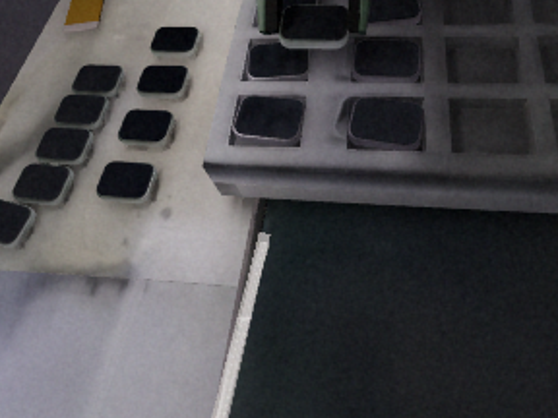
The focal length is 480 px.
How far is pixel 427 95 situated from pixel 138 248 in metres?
0.248

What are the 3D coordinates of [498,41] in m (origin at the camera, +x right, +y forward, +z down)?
(0.157, 0.342, -0.122)

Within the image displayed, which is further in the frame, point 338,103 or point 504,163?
point 338,103

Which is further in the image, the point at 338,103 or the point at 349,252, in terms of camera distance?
the point at 349,252

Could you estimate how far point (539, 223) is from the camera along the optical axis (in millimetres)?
342

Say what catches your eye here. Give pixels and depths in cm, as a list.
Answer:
- dark-topped rounded block (405, 10): 35.9 cm
- black-topped rounded block (59, 148): 43.1 cm

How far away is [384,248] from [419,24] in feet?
0.574

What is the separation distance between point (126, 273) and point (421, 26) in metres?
0.293

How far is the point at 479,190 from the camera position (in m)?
0.307

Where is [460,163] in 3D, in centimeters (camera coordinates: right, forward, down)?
(11.0, 29.6, -2.9)

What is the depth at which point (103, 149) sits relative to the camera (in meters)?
0.441

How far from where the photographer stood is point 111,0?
0.539 metres

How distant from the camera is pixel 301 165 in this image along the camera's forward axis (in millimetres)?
310

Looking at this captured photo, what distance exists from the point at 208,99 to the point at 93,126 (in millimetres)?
108

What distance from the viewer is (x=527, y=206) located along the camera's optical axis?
0.322 m

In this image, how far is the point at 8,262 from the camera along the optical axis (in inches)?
15.71

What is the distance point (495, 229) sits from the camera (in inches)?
13.55
